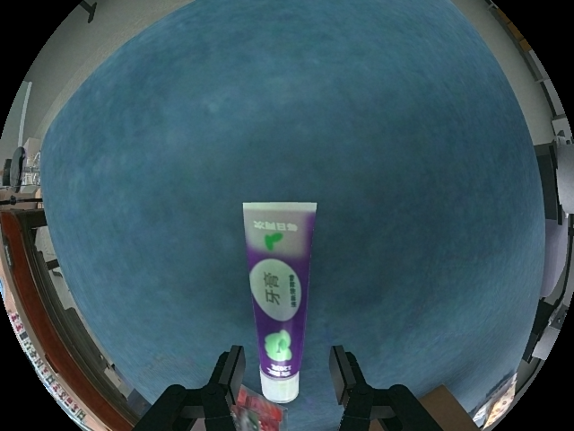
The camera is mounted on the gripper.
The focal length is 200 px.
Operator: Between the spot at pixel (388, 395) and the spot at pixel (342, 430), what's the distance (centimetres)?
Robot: 3.3 cm
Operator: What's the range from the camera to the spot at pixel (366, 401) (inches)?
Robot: 2.5 in
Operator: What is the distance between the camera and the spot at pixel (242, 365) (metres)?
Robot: 0.107 m
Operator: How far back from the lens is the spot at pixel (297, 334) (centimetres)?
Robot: 12.5 cm
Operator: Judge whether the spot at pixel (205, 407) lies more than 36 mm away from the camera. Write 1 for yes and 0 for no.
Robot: 1
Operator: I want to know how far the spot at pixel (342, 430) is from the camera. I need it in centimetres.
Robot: 4.6 cm
